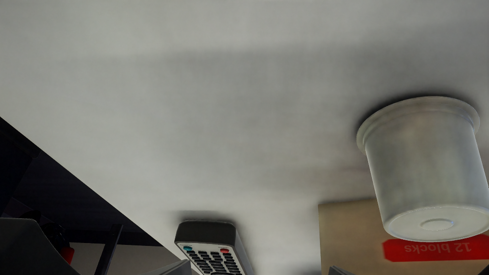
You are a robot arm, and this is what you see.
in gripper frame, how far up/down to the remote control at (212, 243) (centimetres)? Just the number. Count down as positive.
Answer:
6.3
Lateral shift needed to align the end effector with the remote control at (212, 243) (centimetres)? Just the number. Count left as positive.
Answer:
3.6
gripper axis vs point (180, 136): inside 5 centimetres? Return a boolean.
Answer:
false
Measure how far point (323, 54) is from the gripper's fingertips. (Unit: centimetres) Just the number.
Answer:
10.3
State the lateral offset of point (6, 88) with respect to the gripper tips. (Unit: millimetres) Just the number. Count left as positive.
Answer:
121
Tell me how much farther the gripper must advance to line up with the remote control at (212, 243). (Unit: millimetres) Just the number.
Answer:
74
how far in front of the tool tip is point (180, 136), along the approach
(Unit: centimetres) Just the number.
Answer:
4.3
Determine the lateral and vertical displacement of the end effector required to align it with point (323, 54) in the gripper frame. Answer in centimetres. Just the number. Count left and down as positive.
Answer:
(-2.1, -9.9)
